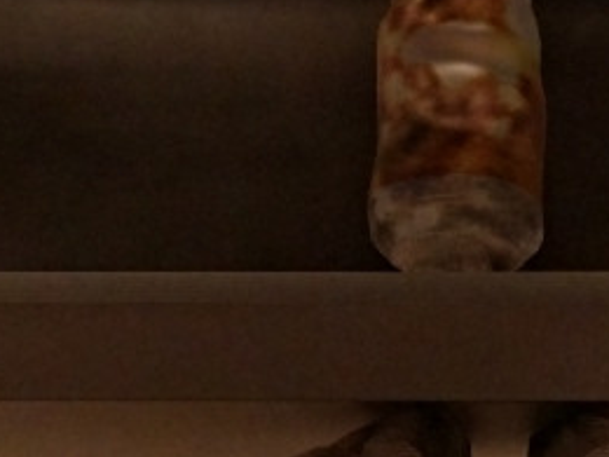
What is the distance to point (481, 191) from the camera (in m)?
0.24

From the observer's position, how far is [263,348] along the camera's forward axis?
14.9cm

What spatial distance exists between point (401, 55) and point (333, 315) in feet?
0.50

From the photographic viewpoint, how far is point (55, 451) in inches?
8.05

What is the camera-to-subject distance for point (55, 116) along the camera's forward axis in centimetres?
36.6

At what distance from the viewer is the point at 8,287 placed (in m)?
0.19

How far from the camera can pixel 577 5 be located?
1.105ft

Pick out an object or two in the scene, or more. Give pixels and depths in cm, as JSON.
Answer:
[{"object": "dented can", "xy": [460, 158], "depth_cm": 25.0}]

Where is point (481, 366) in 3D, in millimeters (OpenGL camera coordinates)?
(33, -25, -138)

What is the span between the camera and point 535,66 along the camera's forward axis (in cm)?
27.7

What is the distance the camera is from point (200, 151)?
13.51 inches

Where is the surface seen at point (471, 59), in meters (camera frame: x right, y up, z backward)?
(0.058, 0.057, -0.261)

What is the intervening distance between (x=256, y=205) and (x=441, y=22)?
0.10 m

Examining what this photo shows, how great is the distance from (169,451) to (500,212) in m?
0.12
